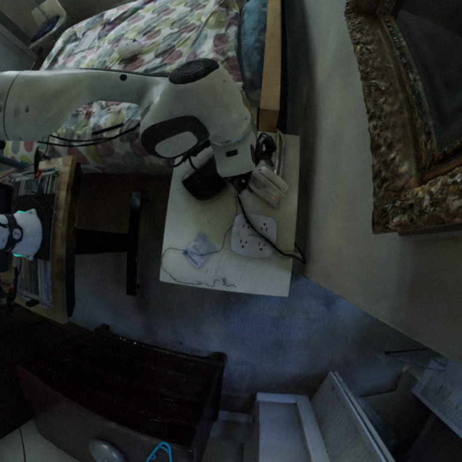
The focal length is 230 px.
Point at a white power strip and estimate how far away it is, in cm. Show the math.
Location: (242, 233)
Edge pixels: (235, 252), (256, 232)
Span in the image = √((256 − 235)² + (252 − 232)²) = 29 px
Actual span ≈ 7.1 cm
Distance from the camera = focal length × actual span / span in the image = 230 × 7.1 / 29 = 56.3 cm
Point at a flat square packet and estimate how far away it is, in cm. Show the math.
Location: (197, 245)
Edge pixels: (189, 260), (208, 240)
Span in the image = √((208 − 189)² + (260 − 240)²) = 28 px
Actual span ≈ 7.5 cm
Distance from the camera = focal length × actual span / span in the image = 230 × 7.5 / 28 = 61.6 cm
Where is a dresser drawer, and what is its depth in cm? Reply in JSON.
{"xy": [130, 373], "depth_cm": 86.7}
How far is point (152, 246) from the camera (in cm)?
132.4
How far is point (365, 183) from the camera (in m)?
0.279
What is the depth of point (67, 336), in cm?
109.9
